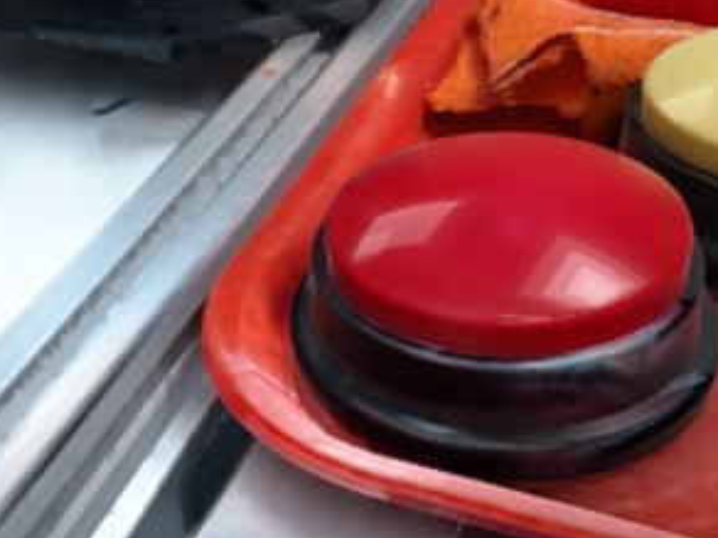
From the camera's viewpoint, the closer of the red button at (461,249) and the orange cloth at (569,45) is the red button.
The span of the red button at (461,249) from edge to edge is 8.7 cm.
